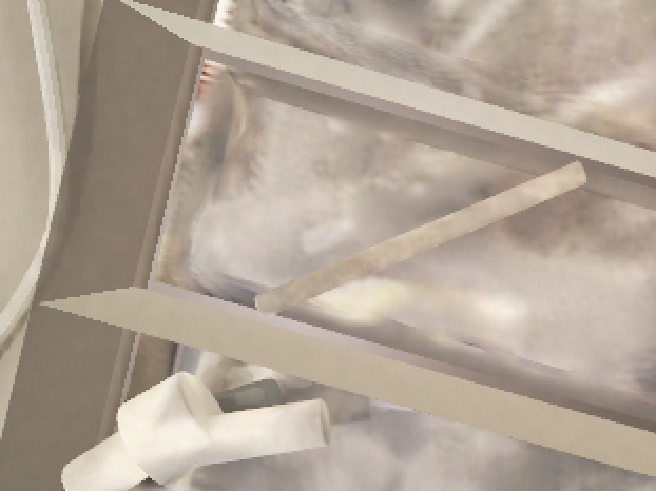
depth of the white fitting seen at (152, 420) ... 14.6 cm
the stick seen at (549, 186) depth estimate ... 15.8 cm
estimated depth of the spot at (441, 144) ... 16.8 cm
camera depth of the spot at (635, 142) ... 16.6 cm
z offset the spot at (190, 165) from the spot at (604, 36) ... 2.6 cm
distance camera to the spot at (235, 89) ... 17.5 cm
